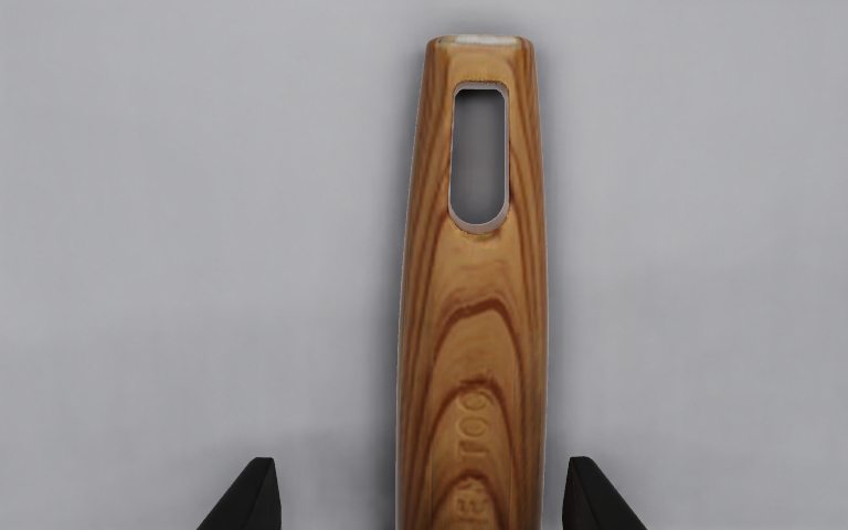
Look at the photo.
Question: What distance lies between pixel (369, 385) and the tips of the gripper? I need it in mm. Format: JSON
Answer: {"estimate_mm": 21}

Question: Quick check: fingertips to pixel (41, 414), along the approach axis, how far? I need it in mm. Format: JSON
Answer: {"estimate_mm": 17}

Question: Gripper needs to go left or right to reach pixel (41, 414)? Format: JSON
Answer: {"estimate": "left"}

